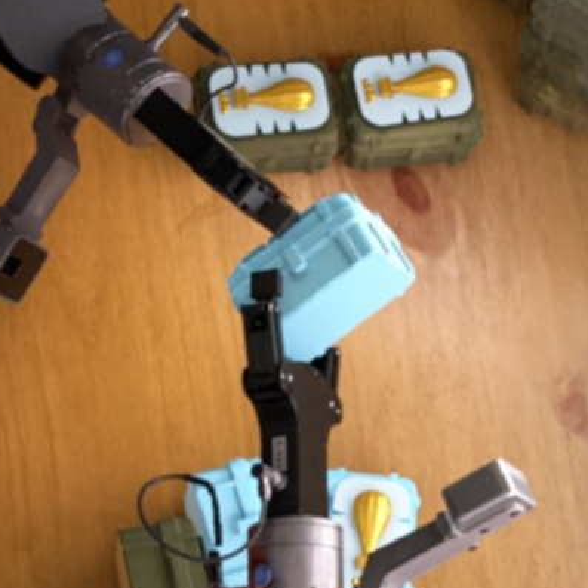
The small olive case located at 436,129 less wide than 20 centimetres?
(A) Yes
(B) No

A

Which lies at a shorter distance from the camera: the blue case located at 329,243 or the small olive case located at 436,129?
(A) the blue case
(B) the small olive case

A

